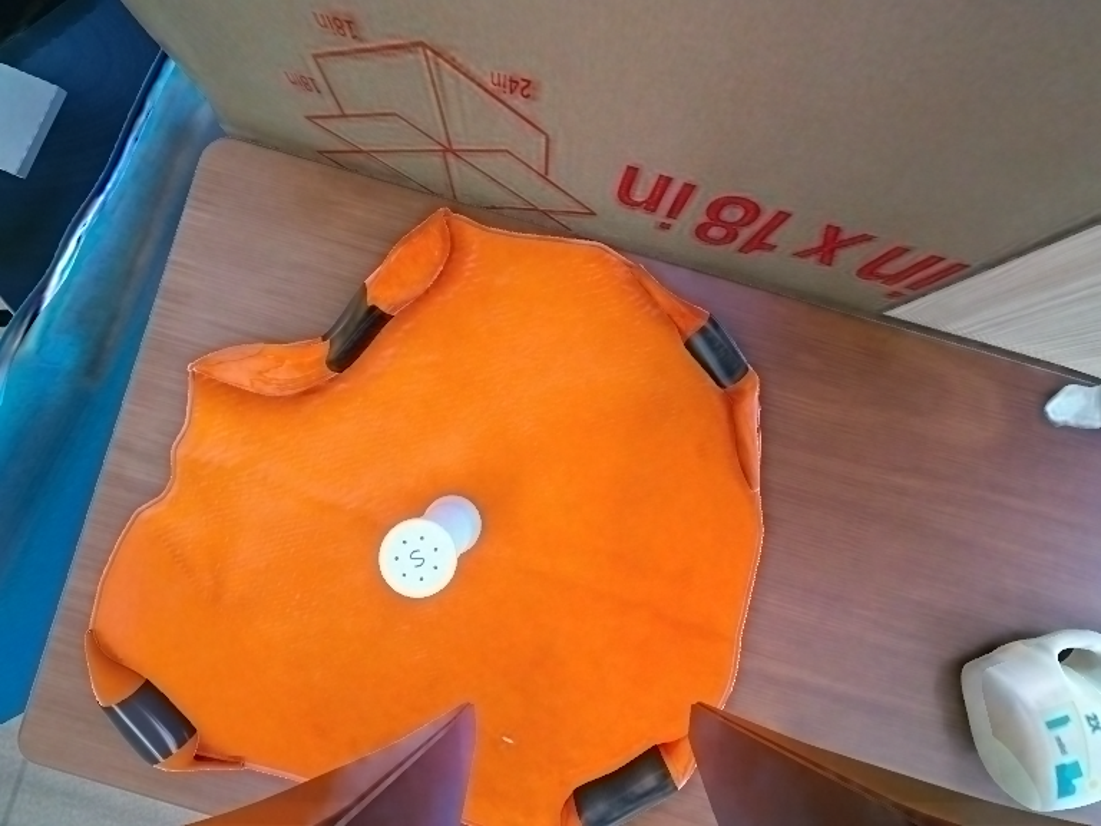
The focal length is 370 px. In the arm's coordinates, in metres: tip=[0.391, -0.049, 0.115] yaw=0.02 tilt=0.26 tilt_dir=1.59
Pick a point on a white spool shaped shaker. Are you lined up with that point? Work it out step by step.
White spool shaped shaker: pixel (403, 562)
Where the gripper would land: (566, 576)
Error right in the picture ≈ -0.064 m
Error up in the picture ≈ 0.024 m
Picture right, in the arm's axes = (cos(yaw), sin(yaw)) = (cos(0.02), sin(0.02)) = (1.000, 0.020)
Picture up, in the arm's axes = (-sin(yaw), cos(yaw)) = (-0.020, 1.000)
Move = error right × picture right + error up × picture up = -0.064 × (1.000, 0.020) + 0.024 × (-0.020, 1.000) = (-0.064, 0.023) m
Target = tip + move = (0.391, -0.049) + (-0.064, 0.023) = (0.327, -0.026) m
Distance to move = √((-0.064)² + 0.023²) = 0.068 m
Lined up (within 0.02 m)? 0.068 ≥ 0.02, so no
